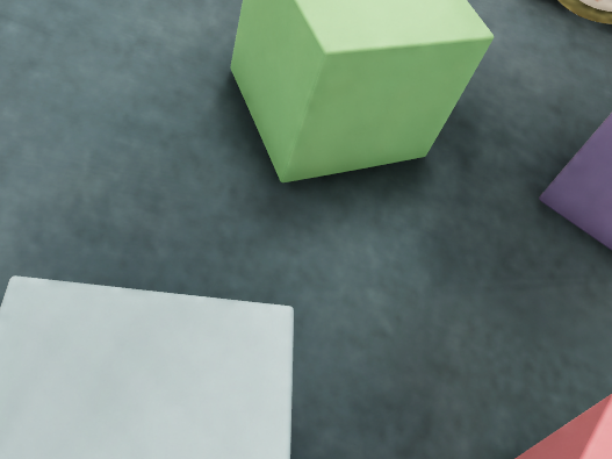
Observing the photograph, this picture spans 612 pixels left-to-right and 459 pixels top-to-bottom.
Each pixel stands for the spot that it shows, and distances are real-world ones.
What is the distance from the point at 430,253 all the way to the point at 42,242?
0.493 feet

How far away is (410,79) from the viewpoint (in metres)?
0.246

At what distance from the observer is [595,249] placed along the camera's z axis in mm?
287

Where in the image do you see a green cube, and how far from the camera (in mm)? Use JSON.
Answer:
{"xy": [383, 93], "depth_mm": 247}

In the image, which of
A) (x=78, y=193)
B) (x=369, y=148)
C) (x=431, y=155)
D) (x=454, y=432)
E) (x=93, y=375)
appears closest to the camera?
(x=93, y=375)

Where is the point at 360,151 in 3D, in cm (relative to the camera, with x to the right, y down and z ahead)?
(2.3, -3.2, 27.3)

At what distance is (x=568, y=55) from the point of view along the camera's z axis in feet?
1.201

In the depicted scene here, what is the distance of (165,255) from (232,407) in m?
0.111

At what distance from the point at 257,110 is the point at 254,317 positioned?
146mm

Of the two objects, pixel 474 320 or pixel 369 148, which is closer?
pixel 474 320

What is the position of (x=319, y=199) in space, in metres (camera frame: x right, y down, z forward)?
(0.006, -0.013, 0.272)

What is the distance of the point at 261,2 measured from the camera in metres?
0.257

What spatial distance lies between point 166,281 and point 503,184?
0.158m

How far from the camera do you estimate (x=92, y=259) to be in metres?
0.234

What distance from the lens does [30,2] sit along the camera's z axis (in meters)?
0.304

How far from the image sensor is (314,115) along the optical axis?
24.2 cm

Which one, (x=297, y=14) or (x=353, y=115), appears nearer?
(x=297, y=14)

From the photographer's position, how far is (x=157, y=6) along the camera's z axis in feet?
1.053
